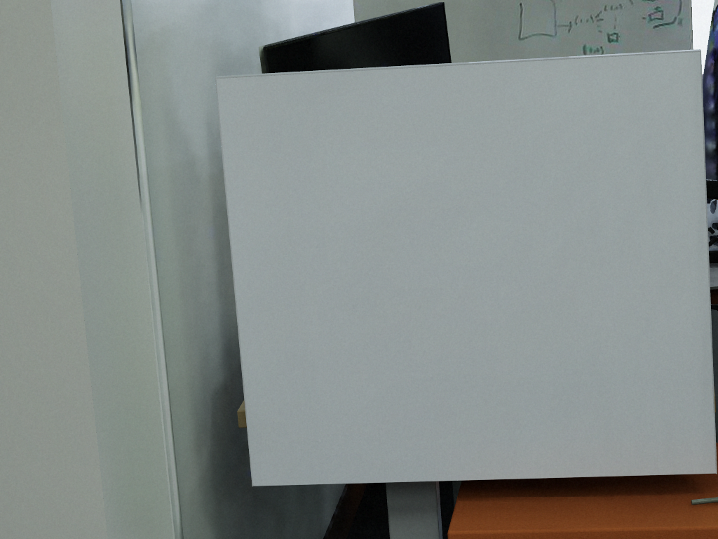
Prompt: Estimate how far from the lens the point at (586, 383) is. Roughly is fine.
Response: 3.3 meters from the camera.

Prompt: farther from camera: the point at (432, 57) or the point at (626, 250)?
Response: The point at (432, 57), it's more distant.

Prompt: I need to know: is the point at (349, 109) nearer the camera than the point at (524, 13) is?
Response: Yes

Prompt: Range to the point at (39, 190)? Roughly is fine.
Response: Estimated at 3.2 meters.

Prompt: Give the 3D distance separating the point at (524, 13) and the point at (432, 57). Roughly is fine.
Response: Around 0.6 meters, point to point.

